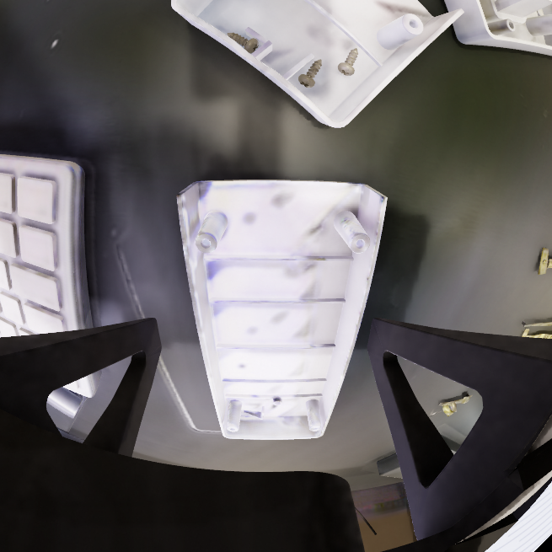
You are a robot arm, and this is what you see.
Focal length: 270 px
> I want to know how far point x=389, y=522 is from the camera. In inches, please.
11 inches.
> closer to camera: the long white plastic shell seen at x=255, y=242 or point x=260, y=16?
Point x=260, y=16.
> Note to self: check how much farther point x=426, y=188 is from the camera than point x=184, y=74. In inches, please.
1 inch.
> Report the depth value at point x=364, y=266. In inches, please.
4 inches.
